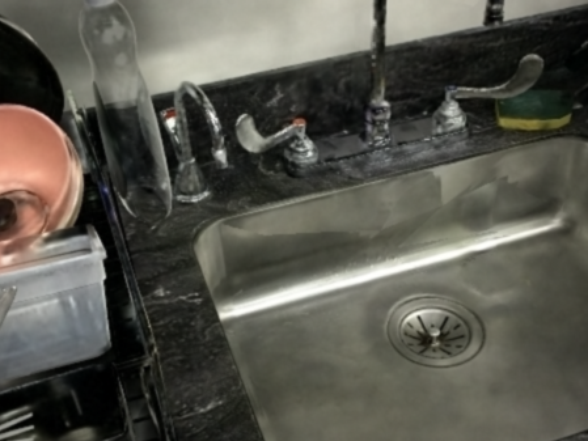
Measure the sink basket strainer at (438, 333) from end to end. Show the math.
True size ≈ 8.4 cm
Opposite edges: (399, 333), (470, 333)
Size in the image = 470 - 399 = 71 px
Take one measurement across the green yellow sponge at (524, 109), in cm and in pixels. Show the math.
True size ≈ 9.4 cm
Opposite edges: (495, 109), (572, 109)
Size in the image = 572 - 495 = 77 px
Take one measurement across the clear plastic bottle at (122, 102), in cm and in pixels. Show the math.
True size ≈ 24.2 cm
Opposite edges: (99, 6), (152, 223)
Size in the image = √((152 - 99)² + (223 - 6)²) = 223 px
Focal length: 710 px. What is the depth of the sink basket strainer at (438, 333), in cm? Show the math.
Distance = focal length × true size / size in the image = 710 × 8.4 / 71 = 84.0 cm
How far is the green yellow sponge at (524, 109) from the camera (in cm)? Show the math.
Distance = focal length × true size / size in the image = 710 × 9.4 / 77 = 86.7 cm
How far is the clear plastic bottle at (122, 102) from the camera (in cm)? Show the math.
Distance = focal length × true size / size in the image = 710 × 24.2 / 223 = 77.0 cm
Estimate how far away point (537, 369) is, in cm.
80.2
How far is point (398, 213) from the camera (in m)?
0.897
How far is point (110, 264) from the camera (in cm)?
74.5
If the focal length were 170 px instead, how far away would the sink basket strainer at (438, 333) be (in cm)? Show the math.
Distance = focal length × true size / size in the image = 170 × 8.4 / 71 = 20.1 cm
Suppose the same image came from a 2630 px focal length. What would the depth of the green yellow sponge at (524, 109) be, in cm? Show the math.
Distance = focal length × true size / size in the image = 2630 × 9.4 / 77 = 321.1 cm
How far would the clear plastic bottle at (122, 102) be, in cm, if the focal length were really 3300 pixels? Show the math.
Distance = focal length × true size / size in the image = 3300 × 24.2 / 223 = 358.1 cm
